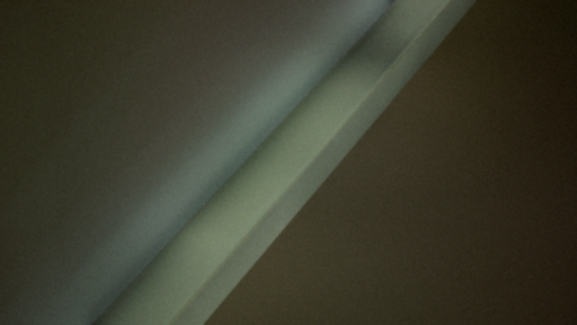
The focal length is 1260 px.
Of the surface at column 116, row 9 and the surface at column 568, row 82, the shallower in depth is the surface at column 116, row 9.
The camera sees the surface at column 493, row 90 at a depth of 446 millimeters.
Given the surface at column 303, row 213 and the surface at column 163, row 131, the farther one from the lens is the surface at column 303, row 213.
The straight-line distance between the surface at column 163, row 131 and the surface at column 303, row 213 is 73 millimeters.
